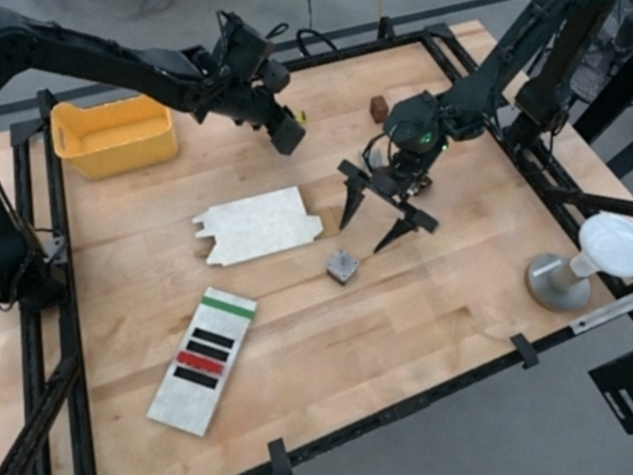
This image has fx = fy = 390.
Q: How far away does pixel (537, 21) sit from the point where this was shot?
A: 47.0 centimetres, roughly.
Q: Is the bin located at (117, 131) set back farther from the camera than the cardboard box located at (258, 232)? Return a boolean.
A: True
Q: How far back from the lens is the lamp located at (608, 248)?
A: I'd say 51.1 centimetres.
Q: For this image, is the camera closer to pixel (487, 440) or not, when compared with pixel (86, 413)? Return a boolean.
A: False
Q: Pixel (321, 252) or pixel (237, 444): which one is nearer the camera?
A: Going with pixel (237, 444).
Q: Estimate the camera's range to pixel (85, 348).
A: It's roughly 62.4 centimetres from the lens.
Q: depth from camera for pixel (103, 210)
A: Close to 73.6 centimetres.
